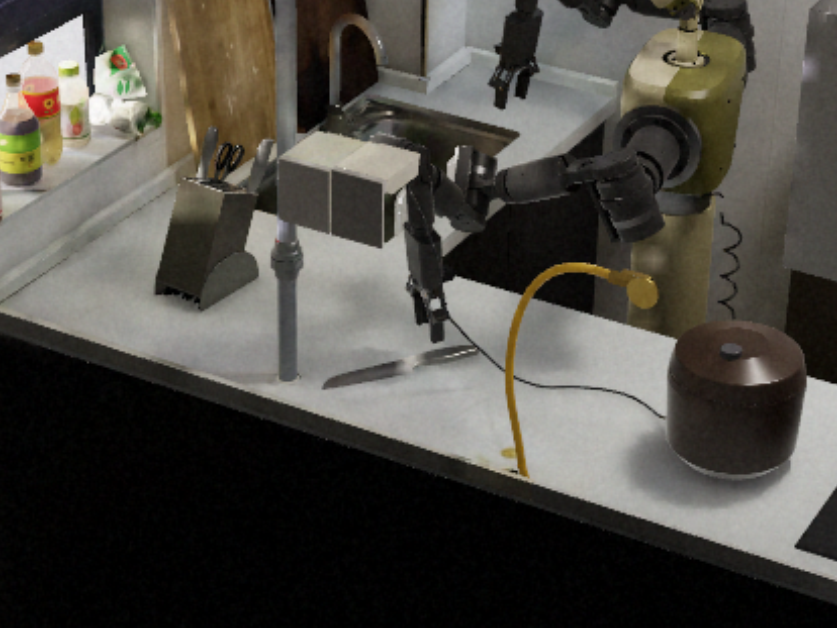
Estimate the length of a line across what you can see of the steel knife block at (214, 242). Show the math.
True span ≈ 24.0 cm
Edge pixels: (198, 308), (230, 183)
Apparent span = √((230 - 198)² + (308 - 183)²) = 129 px
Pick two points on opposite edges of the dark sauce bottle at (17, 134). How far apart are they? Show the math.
True span ≈ 19.6 cm
Edge pixels: (14, 86), (21, 187)
Apparent span = √((21 - 14)² + (187 - 86)²) = 101 px
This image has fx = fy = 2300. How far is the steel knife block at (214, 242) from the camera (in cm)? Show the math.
Depth = focal length × true span / apparent span = 2300 × 24.0 / 129 = 427.9 cm
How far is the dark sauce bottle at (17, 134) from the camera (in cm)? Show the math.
Depth = focal length × true span / apparent span = 2300 × 19.6 / 101 = 446.3 cm
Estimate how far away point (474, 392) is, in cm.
408.4
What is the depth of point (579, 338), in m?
4.270
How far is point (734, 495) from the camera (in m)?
3.841
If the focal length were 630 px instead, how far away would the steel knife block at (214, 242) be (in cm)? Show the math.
Depth = focal length × true span / apparent span = 630 × 24.0 / 129 = 117.2 cm
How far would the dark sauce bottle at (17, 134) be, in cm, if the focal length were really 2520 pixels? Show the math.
Depth = focal length × true span / apparent span = 2520 × 19.6 / 101 = 489.0 cm
